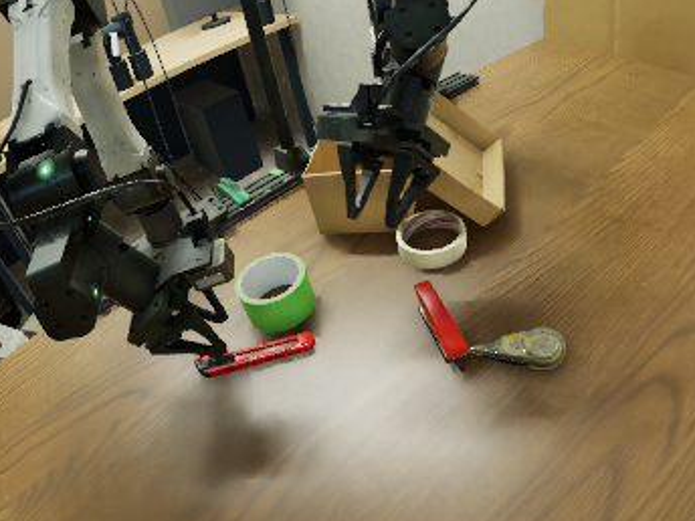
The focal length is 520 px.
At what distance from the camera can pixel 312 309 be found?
63.0 cm

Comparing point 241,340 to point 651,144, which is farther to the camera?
point 651,144

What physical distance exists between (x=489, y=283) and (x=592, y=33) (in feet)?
2.848

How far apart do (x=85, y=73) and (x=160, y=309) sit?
31.6 cm

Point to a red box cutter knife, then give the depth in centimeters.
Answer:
(277, 346), 59.1 centimeters

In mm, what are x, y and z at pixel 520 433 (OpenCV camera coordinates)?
(159, 163, 445)

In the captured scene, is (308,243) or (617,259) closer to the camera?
(617,259)

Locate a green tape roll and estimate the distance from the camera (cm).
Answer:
(295, 303), 60.1 cm

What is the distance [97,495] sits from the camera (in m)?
0.484

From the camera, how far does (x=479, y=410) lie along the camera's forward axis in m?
0.474

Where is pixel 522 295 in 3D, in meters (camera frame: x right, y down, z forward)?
(0.202, 0.042, 0.572)

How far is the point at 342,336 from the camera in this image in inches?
23.18

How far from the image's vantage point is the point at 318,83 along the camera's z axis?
2301 millimetres

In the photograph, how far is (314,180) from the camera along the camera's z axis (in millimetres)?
680

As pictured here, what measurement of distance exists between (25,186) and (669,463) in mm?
619

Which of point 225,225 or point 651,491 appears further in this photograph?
point 225,225

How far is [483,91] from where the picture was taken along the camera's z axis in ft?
3.294

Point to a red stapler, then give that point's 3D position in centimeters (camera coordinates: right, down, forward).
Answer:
[435, 324], at (9.0, 6.6, 52.4)

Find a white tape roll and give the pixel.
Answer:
[409,225]

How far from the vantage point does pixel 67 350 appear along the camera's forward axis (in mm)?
674

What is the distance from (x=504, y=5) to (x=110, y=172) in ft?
3.769
